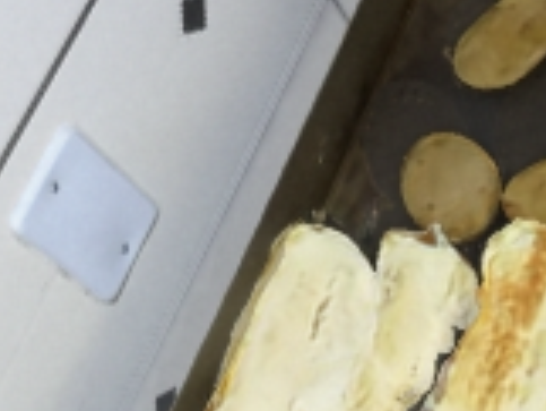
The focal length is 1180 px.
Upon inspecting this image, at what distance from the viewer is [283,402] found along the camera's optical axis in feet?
2.574

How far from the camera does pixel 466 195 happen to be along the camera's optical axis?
820 millimetres

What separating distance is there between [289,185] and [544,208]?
0.182 meters

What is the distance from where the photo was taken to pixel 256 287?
0.830 meters

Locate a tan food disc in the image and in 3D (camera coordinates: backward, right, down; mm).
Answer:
[469, 185], at (-823, 138, -14)

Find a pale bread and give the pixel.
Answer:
[354,358]

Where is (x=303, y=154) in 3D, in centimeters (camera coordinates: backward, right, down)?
(-85.8, 2.3, -3.7)

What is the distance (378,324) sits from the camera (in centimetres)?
78.2

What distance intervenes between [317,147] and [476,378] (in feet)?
0.731

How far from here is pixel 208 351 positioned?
2.626 feet

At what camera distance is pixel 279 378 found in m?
0.794

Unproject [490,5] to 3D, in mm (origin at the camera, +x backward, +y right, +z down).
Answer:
(-913, 169, -155)

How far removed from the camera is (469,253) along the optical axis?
0.807 m

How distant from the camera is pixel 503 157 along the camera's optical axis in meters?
0.834
